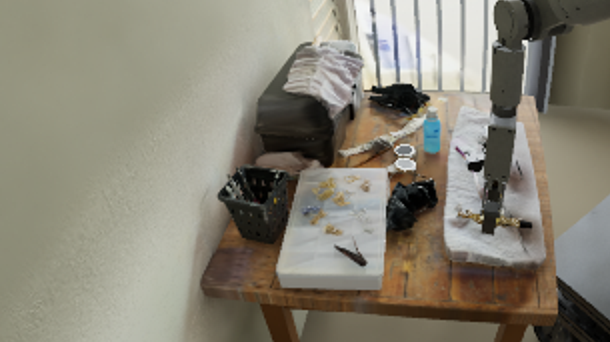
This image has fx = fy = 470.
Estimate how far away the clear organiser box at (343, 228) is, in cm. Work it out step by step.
Real span ≈ 18.2 cm
Opposite edges: (286, 226), (385, 230)
Span in the image = √((385 − 286)² + (230 − 226)²) = 99 px
Depth = focal length × real span ÷ span in the image = 470 × 18.2 ÷ 99 = 86.4 cm
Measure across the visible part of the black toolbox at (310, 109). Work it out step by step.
Real span ≈ 20.9 cm
Opposite edges: (266, 87), (345, 126)
Span in the image = √((345 − 266)² + (126 − 87)²) = 88 px
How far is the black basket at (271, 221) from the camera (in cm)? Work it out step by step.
Real span ≈ 14.5 cm
Opposite edges: (247, 239), (258, 166)
Span in the image = √((258 − 247)² + (239 − 166)²) = 74 px
Depth = focal length × real span ÷ span in the image = 470 × 14.5 ÷ 74 = 92.1 cm
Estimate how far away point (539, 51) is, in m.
2.098
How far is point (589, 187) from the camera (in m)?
1.804
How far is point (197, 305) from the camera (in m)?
0.853
